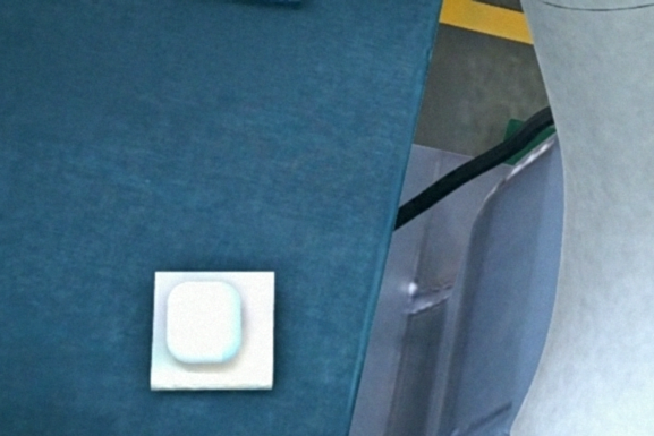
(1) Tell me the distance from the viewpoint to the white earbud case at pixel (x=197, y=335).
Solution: About 974 mm
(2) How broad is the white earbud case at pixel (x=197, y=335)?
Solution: About 44 mm
